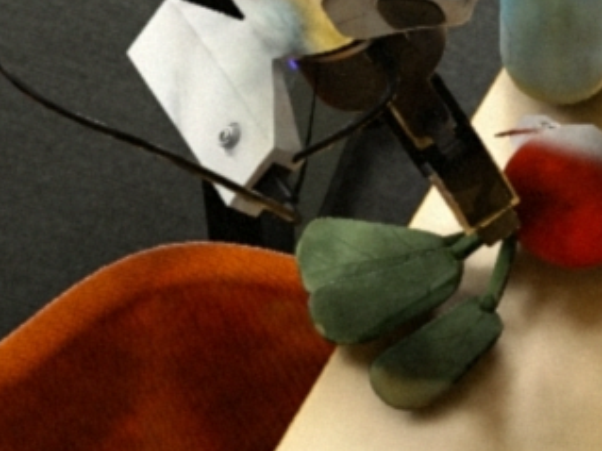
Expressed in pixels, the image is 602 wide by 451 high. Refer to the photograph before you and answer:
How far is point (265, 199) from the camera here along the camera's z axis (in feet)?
3.941

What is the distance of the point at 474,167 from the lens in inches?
51.37

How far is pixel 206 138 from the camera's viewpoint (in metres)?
1.275

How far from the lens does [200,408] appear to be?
1.596m

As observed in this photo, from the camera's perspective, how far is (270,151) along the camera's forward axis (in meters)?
1.238

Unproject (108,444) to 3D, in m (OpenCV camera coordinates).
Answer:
(-0.114, 0.130, 1.582)

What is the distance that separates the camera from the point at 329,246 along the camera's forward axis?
1444 millimetres

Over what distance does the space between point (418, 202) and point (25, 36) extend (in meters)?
0.450

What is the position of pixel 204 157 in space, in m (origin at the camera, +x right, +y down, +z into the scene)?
(-0.046, -0.032, 1.272)

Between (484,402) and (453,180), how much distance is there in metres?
0.145

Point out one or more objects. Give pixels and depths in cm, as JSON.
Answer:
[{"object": "red round toy", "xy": [576, 178], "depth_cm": 140.2}]

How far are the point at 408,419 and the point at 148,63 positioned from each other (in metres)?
0.232

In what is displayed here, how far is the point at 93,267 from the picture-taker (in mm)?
2456

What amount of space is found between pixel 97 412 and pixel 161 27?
0.319 metres

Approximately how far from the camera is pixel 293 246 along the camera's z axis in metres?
2.350
